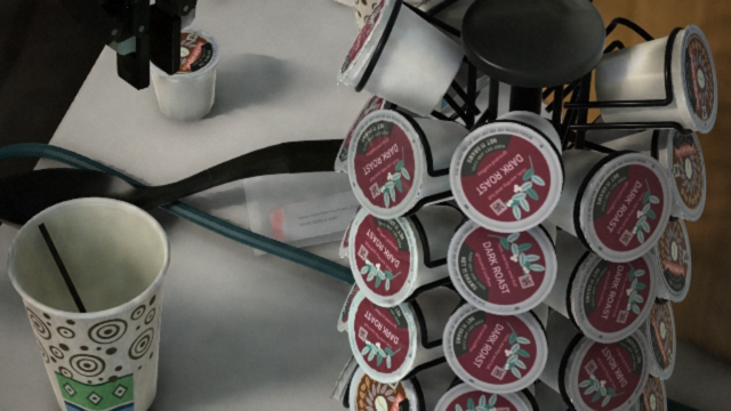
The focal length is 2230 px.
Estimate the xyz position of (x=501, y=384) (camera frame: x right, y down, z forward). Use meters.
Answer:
(0.065, 0.085, 1.060)

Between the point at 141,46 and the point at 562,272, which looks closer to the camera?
the point at 562,272

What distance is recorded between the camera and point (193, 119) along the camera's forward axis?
4.780 ft

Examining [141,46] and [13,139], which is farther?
[13,139]

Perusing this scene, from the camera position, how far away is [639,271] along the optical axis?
1042 mm

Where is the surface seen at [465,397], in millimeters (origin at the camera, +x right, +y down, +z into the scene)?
(49, 94, 1092)

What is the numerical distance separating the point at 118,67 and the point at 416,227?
0.266 m

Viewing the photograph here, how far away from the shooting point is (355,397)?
3.790 ft

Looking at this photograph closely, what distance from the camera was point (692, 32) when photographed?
101.1 cm

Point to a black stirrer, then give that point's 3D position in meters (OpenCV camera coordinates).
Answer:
(49, 242), at (-0.176, 0.021, 1.242)

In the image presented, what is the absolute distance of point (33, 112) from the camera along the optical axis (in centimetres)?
273.7

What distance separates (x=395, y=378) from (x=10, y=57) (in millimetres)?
1794

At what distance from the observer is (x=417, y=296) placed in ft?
3.456

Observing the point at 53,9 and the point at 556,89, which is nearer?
the point at 556,89

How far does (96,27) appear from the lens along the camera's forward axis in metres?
1.177

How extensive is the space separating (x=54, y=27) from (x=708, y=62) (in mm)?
1909

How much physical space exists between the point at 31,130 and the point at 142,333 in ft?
5.001

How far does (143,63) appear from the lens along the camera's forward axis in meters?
1.221

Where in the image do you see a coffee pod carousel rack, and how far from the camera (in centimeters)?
(521, 56), 99.2 centimeters
